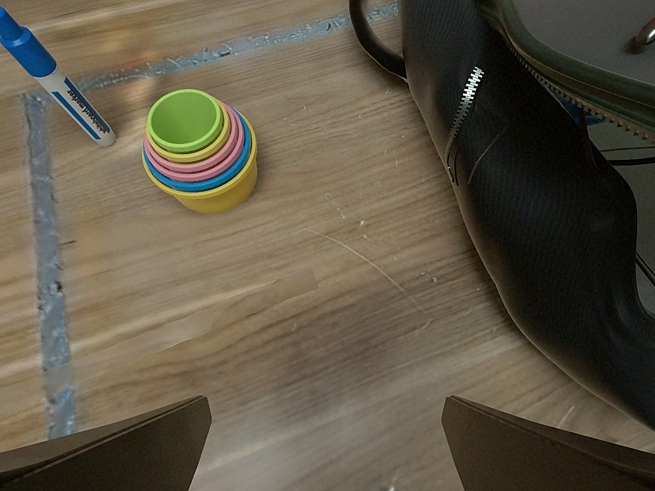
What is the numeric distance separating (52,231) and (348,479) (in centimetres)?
29.5

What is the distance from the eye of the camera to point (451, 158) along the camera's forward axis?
0.788ft

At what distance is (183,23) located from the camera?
1.240 ft

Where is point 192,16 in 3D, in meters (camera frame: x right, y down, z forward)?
(-0.144, -0.246, 0.382)

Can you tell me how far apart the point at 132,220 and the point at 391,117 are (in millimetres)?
247

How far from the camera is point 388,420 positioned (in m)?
0.244

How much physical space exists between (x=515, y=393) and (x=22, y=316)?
36.5cm

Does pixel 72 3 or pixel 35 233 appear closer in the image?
pixel 35 233

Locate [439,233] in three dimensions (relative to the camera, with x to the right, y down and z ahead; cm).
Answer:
(9.2, -1.0, 29.4)

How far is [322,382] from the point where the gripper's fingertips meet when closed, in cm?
14.7

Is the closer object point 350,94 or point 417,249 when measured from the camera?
point 417,249

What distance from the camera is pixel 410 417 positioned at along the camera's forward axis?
24.5cm

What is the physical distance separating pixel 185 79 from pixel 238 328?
25.2 cm

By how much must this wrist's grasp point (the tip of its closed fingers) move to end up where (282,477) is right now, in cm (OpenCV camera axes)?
(-2.9, 10.0, 11.9)

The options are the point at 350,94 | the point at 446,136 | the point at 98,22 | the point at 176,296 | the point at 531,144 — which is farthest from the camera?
the point at 98,22

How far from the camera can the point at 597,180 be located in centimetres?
18.6

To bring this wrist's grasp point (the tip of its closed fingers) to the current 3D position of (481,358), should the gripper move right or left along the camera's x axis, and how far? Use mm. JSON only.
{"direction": "right", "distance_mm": 113}

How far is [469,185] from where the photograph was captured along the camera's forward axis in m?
0.222

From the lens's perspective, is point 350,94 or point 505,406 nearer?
point 505,406

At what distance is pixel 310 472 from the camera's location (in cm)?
23.3

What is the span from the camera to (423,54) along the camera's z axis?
25.5cm

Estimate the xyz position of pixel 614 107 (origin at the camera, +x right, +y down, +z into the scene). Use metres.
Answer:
(0.109, -0.052, 0.135)

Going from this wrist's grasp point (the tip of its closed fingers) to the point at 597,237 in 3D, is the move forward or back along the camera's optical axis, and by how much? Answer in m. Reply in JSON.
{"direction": "forward", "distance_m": 0.059}

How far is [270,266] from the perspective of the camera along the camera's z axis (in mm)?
283

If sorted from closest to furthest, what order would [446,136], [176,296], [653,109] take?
[653,109] < [446,136] < [176,296]

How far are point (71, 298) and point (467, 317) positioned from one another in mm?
302

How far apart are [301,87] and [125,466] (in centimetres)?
34.2
